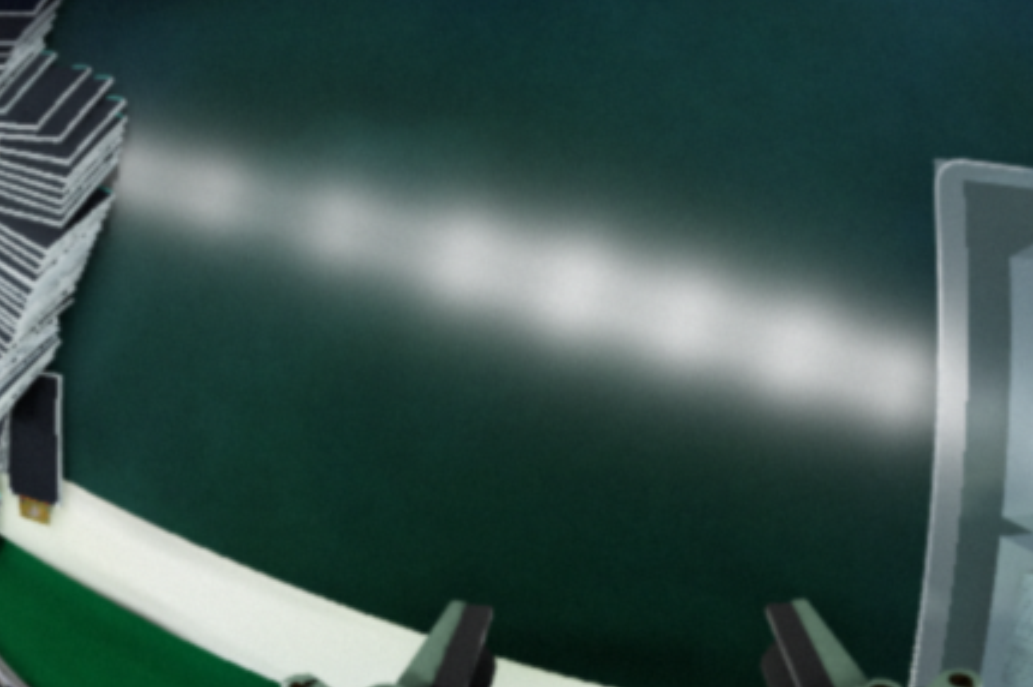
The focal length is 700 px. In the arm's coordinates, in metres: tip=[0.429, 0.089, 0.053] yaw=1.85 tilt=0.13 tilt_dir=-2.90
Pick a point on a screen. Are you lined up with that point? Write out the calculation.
Screen: pixel (63, 174)
Going straight down, the gripper lands at: (625, 571)
Offset right in the picture ≈ -0.234 m
Offset up in the picture ≈ 0.156 m
Picture right, in the arm's axes = (cos(yaw), sin(yaw)) = (cos(1.85), sin(1.85)) = (-0.276, 0.961)
Picture up, in the arm's axes = (-sin(yaw), cos(yaw)) = (-0.961, -0.276)
Move = offset right × picture right + offset up × picture up = -0.234 × (-0.276, 0.961) + 0.156 × (-0.961, -0.276) = (-0.085, -0.268) m
Goal = tip + move = (0.429, 0.089) + (-0.085, -0.268) = (0.344, -0.179) m
Length of the move = √((-0.085)² + (-0.268)²) = 0.281 m
Lined up (within 0.02 m)? 0.281 ≥ 0.02, so no
